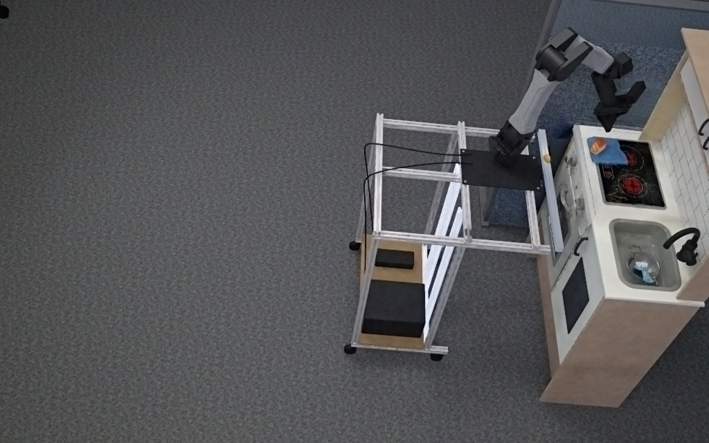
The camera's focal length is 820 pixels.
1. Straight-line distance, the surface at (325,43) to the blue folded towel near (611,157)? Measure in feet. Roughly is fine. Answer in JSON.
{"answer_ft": 5}
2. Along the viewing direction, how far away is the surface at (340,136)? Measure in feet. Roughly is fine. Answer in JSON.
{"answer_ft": 11}
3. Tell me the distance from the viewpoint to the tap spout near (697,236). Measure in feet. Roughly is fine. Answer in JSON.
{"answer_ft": 7}
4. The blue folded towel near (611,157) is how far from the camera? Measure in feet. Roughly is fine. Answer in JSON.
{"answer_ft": 8}
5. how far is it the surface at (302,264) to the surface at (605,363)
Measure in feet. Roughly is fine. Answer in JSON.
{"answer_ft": 4}
